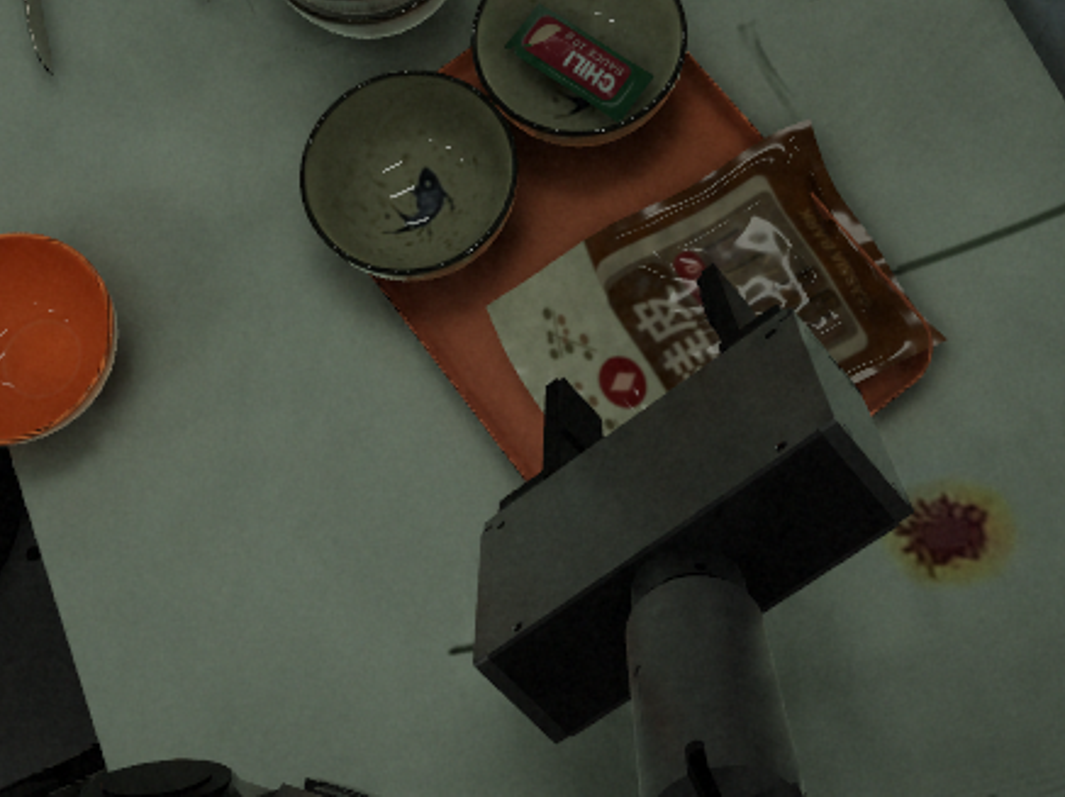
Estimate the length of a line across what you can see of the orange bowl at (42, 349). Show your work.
Actual span ≈ 11.5 cm
Edge pixels: (7, 234), (7, 445)
Span in pixels = 445 - 234 = 211 px
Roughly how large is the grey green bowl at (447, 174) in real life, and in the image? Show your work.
Actual span ≈ 11.5 cm
Edge pixels: (299, 175), (518, 175)
Span in pixels = 518 - 299 = 219 px
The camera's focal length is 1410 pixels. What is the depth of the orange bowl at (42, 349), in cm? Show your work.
Depth = focal length × actual span / span in pixels = 1410 × 11.5 / 211 = 76.8 cm
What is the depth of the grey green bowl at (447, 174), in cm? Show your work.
Depth = focal length × actual span / span in pixels = 1410 × 11.5 / 219 = 74.0 cm
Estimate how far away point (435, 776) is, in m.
0.699
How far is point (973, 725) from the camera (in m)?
0.687
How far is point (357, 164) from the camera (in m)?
0.773
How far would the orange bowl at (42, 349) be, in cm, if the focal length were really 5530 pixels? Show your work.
Depth = focal length × actual span / span in pixels = 5530 × 11.5 / 211 = 301.4 cm
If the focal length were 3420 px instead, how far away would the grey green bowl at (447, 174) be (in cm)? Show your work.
Depth = focal length × actual span / span in pixels = 3420 × 11.5 / 219 = 179.6 cm
